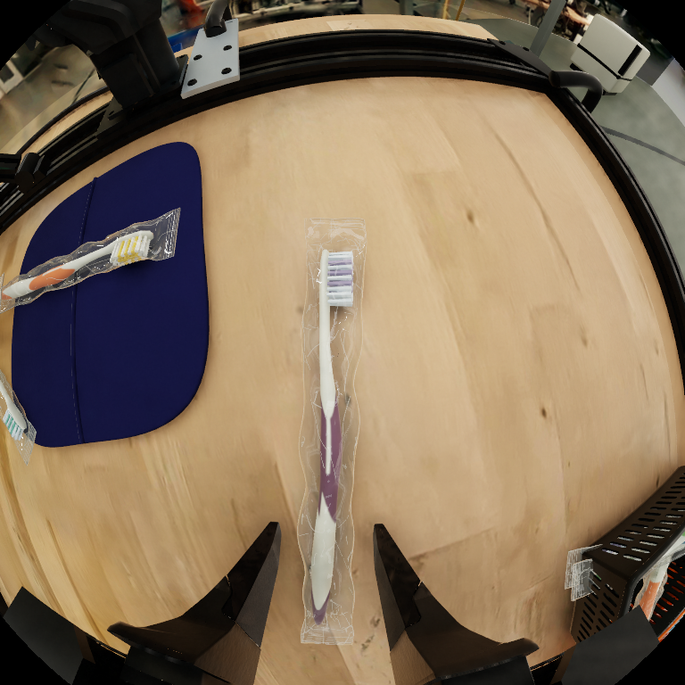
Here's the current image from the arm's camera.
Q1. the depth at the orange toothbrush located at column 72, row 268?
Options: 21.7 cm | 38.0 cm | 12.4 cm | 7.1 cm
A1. 12.4 cm

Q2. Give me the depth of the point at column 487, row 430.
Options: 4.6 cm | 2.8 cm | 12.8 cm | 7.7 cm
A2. 12.8 cm

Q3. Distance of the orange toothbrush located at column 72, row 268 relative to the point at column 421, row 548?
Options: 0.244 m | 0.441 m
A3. 0.244 m

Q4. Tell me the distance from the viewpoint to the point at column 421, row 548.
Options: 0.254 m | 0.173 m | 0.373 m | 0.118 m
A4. 0.118 m

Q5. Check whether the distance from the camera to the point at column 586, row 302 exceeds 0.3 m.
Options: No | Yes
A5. No

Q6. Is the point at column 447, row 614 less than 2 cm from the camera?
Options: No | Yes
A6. No

